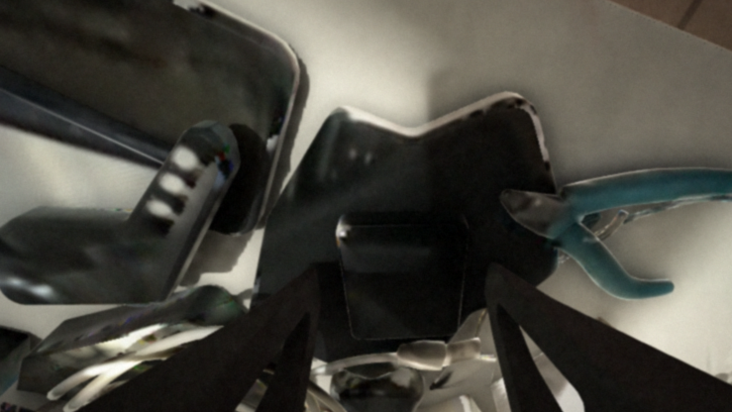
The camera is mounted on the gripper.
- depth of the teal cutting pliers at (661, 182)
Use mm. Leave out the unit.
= 97
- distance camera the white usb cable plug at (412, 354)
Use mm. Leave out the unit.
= 135
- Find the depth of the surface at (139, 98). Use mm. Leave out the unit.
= 101
